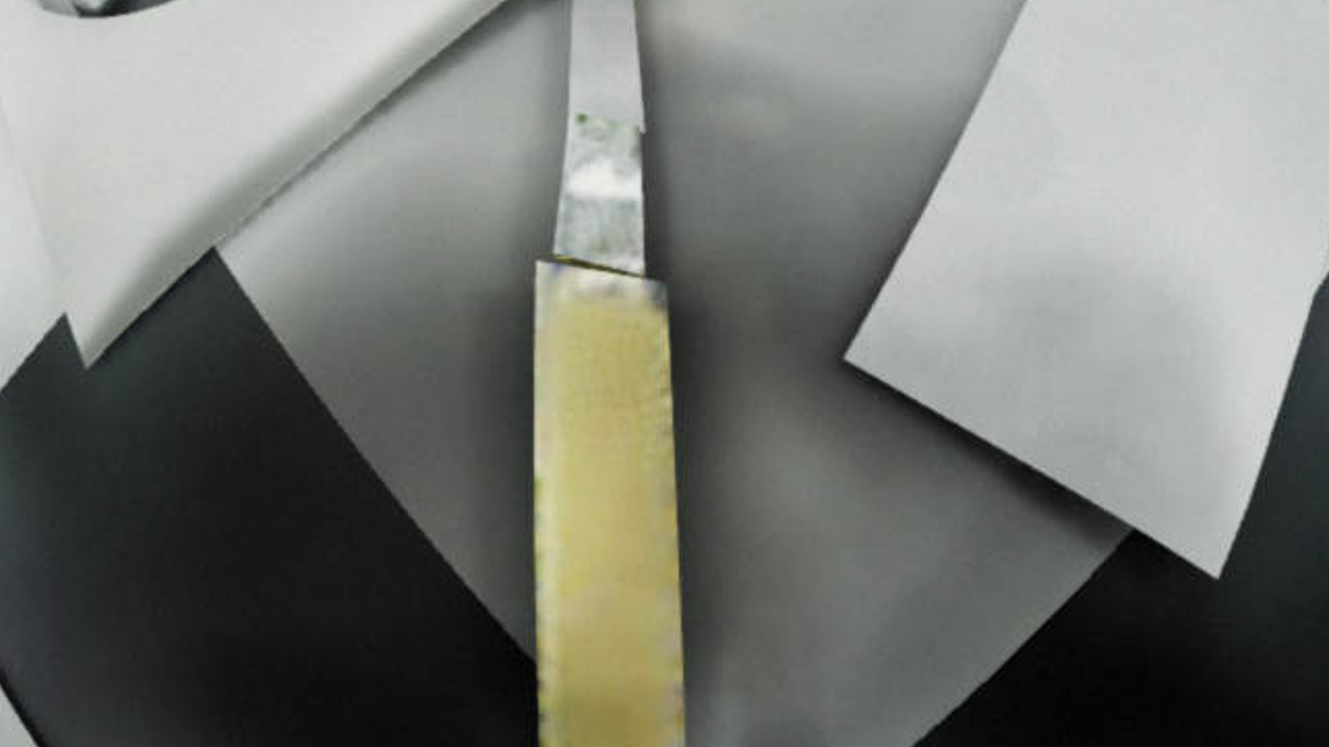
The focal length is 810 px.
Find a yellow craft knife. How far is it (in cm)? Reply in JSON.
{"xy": [578, 499], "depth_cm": 9.1}
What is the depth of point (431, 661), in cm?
10.1
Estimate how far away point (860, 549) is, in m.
0.101
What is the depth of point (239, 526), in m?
0.103
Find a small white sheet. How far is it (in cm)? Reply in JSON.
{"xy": [1112, 352], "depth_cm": 9.9}
